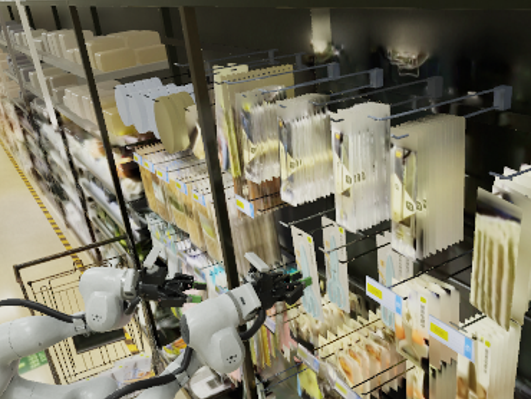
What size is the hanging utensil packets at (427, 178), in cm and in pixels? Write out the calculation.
True size ≈ 27.6 cm
Edge pixels: (427, 115), (427, 256)
Apparent size = 256 - 115 = 141 px
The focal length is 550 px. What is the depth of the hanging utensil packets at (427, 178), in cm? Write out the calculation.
Depth = focal length × true size / apparent size = 550 × 27.6 / 141 = 107.7 cm
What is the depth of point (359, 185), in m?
1.194
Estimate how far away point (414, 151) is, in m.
1.004
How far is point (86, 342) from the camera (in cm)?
244.8
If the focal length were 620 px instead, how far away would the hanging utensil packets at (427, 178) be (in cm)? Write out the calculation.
Depth = focal length × true size / apparent size = 620 × 27.6 / 141 = 121.4 cm
